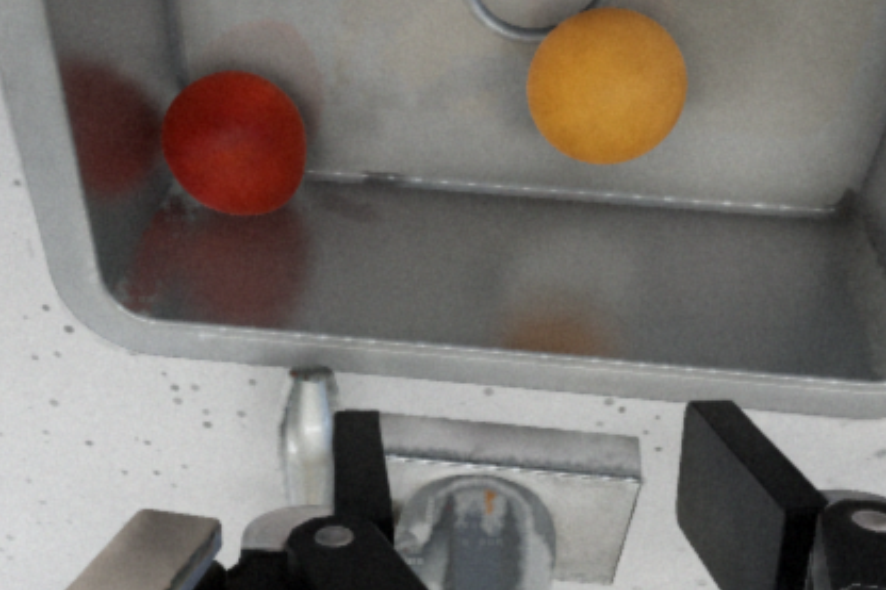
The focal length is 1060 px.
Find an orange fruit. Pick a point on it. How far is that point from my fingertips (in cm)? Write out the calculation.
Where the fingertips would meet: at (526, 447), depth ≈ 16.7 cm
Orange fruit: at (616, 84), depth ≈ 26.6 cm
Forward = object depth − fingertip depth = 26.6 − 16.7 = 9.9 cm
Right of the fingertips ≈ 3.9 cm
Down from the fingertips ≈ -8.6 cm
Total distance = √(forward² + right² + down²) = √(9.9² + 3.9² + (-8.6)²) = 13.7 cm
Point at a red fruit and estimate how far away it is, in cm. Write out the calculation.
Pixel: (258, 152)
Edge pixels: (162, 142), (306, 142)
Apparent span = 306 − 162 = 144 px
Real span ≈ 4.2 cm
Depth = focal length × real span ÷ apparent span = 1060 × 4.2 ÷ 144 = 30.9 cm
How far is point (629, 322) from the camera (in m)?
0.299
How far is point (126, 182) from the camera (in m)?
0.299
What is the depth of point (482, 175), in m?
0.333
